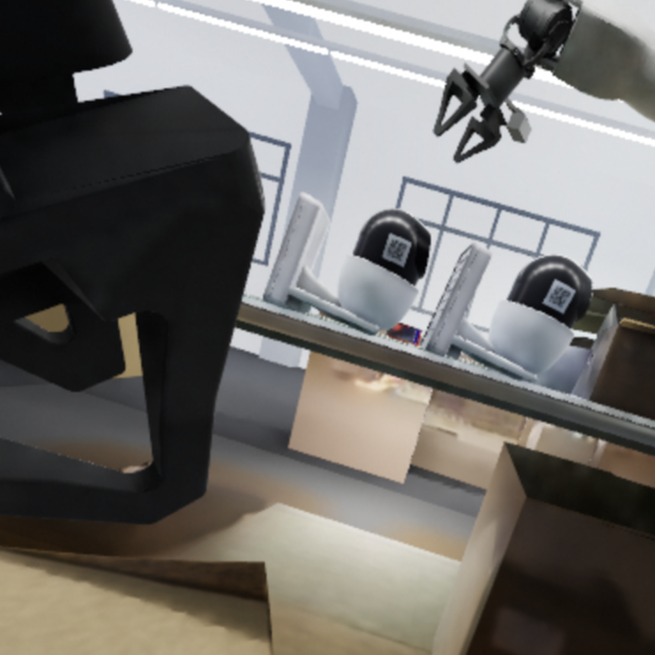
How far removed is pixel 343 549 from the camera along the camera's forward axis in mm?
1360

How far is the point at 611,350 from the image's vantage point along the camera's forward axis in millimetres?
585

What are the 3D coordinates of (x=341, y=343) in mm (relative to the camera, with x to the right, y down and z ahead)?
(20, 27, 386)

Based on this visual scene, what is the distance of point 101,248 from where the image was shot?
47 millimetres

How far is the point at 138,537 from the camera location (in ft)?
4.131

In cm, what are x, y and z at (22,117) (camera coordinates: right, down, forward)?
(-2.8, -1.7, 5.8)

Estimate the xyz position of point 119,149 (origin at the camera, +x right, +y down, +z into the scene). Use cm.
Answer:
(-1.8, -1.4, 5.2)

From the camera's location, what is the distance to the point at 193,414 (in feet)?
0.261

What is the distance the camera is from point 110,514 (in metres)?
0.086

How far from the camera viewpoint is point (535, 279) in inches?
21.49

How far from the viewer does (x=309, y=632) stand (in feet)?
3.022

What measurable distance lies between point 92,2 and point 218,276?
28 mm

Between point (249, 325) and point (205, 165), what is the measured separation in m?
0.822

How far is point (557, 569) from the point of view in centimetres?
50.8
